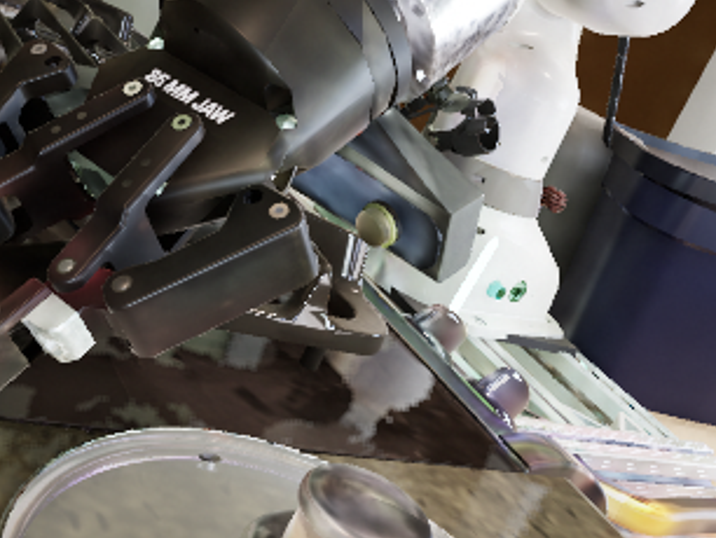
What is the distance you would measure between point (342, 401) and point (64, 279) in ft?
0.74

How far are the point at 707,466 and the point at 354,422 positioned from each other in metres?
0.49

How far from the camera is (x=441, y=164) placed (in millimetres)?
378

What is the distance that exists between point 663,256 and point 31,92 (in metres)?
0.71

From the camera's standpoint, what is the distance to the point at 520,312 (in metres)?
0.95

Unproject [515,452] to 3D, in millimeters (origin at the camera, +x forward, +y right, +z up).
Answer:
(514, 80, -92)

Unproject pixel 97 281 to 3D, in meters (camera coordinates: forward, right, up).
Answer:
(0.285, -0.074, -0.003)

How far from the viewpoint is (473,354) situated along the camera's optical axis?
34.10 inches

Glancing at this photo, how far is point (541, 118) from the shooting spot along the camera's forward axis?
2.787ft

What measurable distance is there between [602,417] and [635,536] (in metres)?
0.17

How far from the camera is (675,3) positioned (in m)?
0.76

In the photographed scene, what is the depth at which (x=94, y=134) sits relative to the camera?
0.31m

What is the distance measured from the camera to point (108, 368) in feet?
1.35

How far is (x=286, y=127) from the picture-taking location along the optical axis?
1.016 feet

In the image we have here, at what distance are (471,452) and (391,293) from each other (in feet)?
1.29

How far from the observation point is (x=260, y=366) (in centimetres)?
47.9

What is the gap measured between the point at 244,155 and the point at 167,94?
0.133 feet

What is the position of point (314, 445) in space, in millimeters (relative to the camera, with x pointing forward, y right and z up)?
(432, -18, -74)
